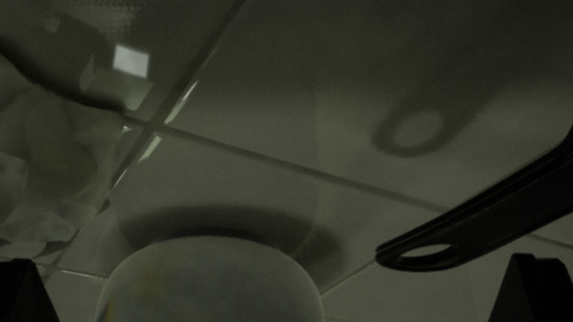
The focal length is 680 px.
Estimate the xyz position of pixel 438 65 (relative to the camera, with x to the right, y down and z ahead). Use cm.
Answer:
(3.9, -2.4, 17.3)

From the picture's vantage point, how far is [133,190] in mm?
223

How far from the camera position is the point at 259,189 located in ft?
0.737

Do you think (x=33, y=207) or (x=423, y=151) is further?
(x=423, y=151)

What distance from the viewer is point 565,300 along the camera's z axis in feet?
0.277

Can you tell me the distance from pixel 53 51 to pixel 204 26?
0.038 metres

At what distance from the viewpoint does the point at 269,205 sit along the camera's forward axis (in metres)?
0.234

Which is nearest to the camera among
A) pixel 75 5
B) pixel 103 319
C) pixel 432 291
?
pixel 75 5

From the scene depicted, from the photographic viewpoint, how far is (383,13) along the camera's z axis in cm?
15.7

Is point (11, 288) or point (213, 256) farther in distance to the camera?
point (213, 256)

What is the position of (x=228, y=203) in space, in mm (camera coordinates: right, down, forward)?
(-20, 14, 232)

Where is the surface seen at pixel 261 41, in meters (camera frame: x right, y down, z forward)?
(-0.006, -0.029, 0.164)

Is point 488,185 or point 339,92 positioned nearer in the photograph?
point 339,92

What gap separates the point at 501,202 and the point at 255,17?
68mm

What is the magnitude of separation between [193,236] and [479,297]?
144 millimetres

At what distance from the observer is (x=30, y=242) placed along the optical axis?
20.1cm

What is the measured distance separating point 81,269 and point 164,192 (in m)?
0.074

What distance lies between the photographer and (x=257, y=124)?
0.194 metres

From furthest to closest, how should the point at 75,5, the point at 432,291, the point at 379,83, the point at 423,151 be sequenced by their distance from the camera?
1. the point at 432,291
2. the point at 423,151
3. the point at 379,83
4. the point at 75,5

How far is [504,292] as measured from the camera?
94 mm

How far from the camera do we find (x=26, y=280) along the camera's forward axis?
0.294ft

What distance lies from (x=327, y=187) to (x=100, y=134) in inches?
3.10

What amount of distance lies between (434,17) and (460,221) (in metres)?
0.048
